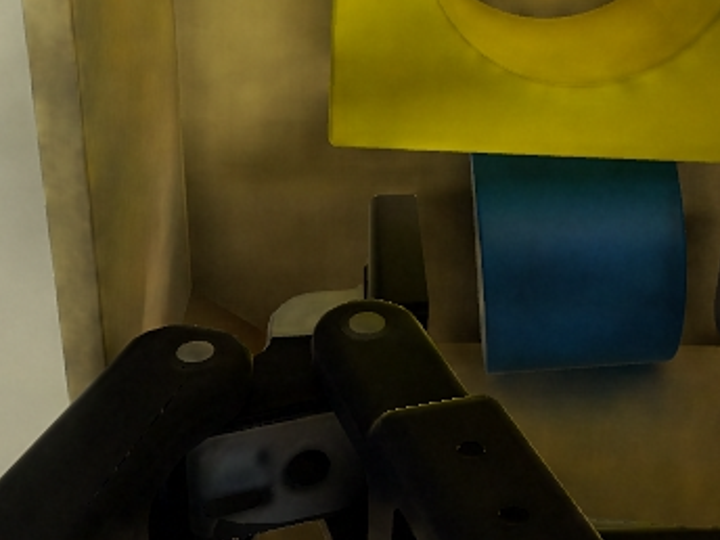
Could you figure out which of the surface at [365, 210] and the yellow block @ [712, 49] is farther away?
the surface at [365, 210]
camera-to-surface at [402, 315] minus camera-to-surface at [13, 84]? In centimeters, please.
-5.1 cm
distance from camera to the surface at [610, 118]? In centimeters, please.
14.0 cm
